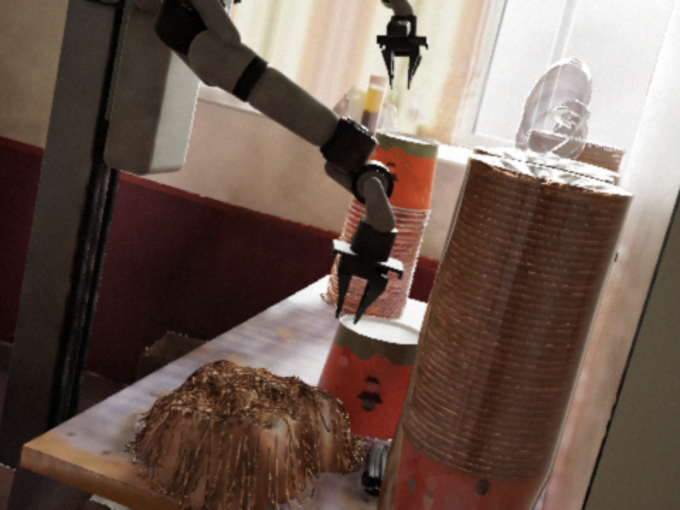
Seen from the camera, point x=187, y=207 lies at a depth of 2.79 meters.
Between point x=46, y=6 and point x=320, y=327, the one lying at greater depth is point x=46, y=6.
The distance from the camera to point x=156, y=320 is 2.88 meters.
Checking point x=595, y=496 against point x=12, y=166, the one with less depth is point x=595, y=496.
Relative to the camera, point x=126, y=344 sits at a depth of 2.92 meters.
